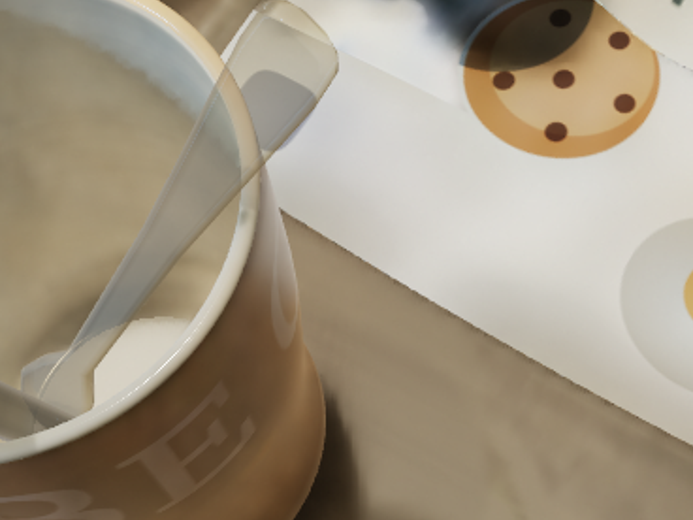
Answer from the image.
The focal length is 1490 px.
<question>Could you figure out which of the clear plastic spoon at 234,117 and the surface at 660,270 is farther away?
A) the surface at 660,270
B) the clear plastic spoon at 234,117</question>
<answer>A)</answer>
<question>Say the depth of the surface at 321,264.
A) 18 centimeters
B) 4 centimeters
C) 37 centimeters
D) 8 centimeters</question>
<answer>C)</answer>
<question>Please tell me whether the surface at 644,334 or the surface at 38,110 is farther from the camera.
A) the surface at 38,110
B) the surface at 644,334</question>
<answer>B)</answer>
